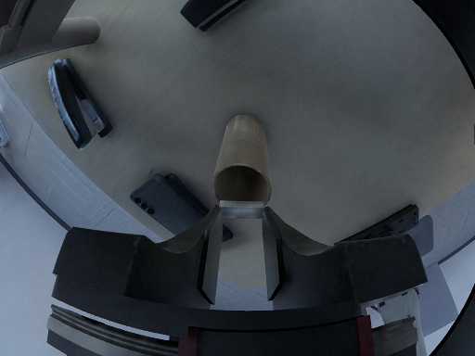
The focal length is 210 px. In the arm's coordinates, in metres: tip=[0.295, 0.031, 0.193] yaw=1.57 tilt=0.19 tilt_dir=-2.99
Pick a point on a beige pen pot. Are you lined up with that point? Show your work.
Beige pen pot: at (251, 171)
Spot straight below the gripper: (245, 136)
Gap right in the picture ~ 0.009 m
Gap up in the picture ~ -0.027 m
Picture right, in the arm's axes = (cos(yaw), sin(yaw)) = (cos(1.57), sin(1.57)) = (0.001, 1.000)
Picture up, in the arm's axes = (-sin(yaw), cos(yaw)) = (-1.000, 0.001)
Move = gap right * picture right + gap up * picture up = 0.009 * (0.001, 1.000) + (-0.027) * (-1.000, 0.001) = (0.027, 0.009) m
New position = tip + move = (0.295, 0.031) + (0.027, 0.009) = (0.322, 0.040) m
Length of the move = sqrt(0.027**2 + 0.009**2) = 0.028 m
Lined up (within 0.02 m)? 0.028 >= 0.02, so no
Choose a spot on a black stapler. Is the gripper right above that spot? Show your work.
Black stapler: at (70, 101)
Spot straight below the gripper: (245, 136)
Gap right in the picture ~ -0.207 m
Gap up in the picture ~ 0.066 m
Picture right, in the arm's axes = (cos(yaw), sin(yaw)) = (cos(1.57), sin(1.57)) = (0.001, 1.000)
Picture up, in the arm's axes = (-sin(yaw), cos(yaw)) = (-1.000, 0.001)
Move = gap right * picture right + gap up * picture up = -0.207 * (0.001, 1.000) + 0.066 * (-1.000, 0.001) = (-0.066, -0.207) m
New position = tip + move = (0.295, 0.031) + (-0.066, -0.207) = (0.229, -0.176) m
Length of the move = sqrt((-0.066)**2 + (-0.207)**2) = 0.217 m
Lined up (within 0.02 m)? 0.217 >= 0.02, so no
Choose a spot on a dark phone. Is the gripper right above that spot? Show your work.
Dark phone: at (184, 187)
Spot straight below the gripper: (245, 136)
Gap right in the picture ~ -0.085 m
Gap up in the picture ~ -0.085 m
Picture right, in the arm's axes = (cos(yaw), sin(yaw)) = (cos(1.57), sin(1.57)) = (0.001, 1.000)
Picture up, in the arm's axes = (-sin(yaw), cos(yaw)) = (-1.000, 0.001)
Move = gap right * picture right + gap up * picture up = -0.085 * (0.001, 1.000) + (-0.085) * (-1.000, 0.001) = (0.085, -0.085) m
New position = tip + move = (0.295, 0.031) + (0.085, -0.085) = (0.380, -0.054) m
Length of the move = sqrt(0.085**2 + (-0.085)**2) = 0.120 m
Lined up (within 0.02 m)? 0.120 >= 0.02, so no
